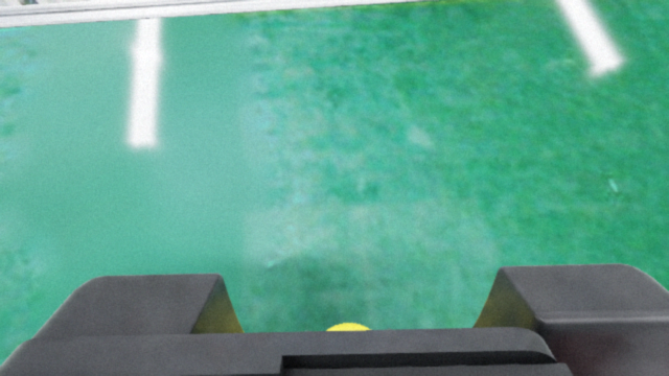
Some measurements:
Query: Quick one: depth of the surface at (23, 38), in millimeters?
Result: About 254 mm.
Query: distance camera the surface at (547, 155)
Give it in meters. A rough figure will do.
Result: About 0.21 m.
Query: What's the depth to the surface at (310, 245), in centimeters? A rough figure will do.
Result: About 20 cm.
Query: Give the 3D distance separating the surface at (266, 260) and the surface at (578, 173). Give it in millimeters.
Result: About 181 mm.
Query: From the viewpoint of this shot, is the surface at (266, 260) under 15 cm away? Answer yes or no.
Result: No.
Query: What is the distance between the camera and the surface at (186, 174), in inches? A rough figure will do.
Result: About 8 in.
